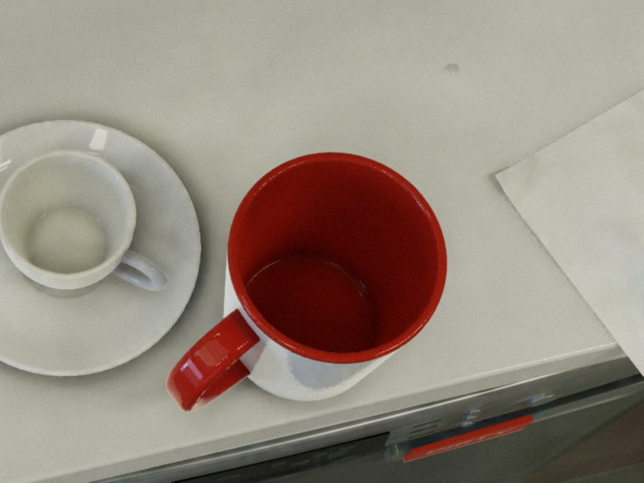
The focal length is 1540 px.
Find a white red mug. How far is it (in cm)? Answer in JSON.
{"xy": [306, 225], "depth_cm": 72.3}
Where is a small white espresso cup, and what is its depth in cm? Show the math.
Position in the image: (45, 230)
Edges: (40, 154), (94, 282)
Apparent size = √((94 - 40)² + (282 - 154)²) = 139 px
Actual size ≈ 6.4 cm
Depth = focal length · actual size / apparent size = 1540 · 6.4 / 139 = 70.9 cm
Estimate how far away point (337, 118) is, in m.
0.787
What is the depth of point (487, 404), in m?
0.823
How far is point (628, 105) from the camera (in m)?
0.803
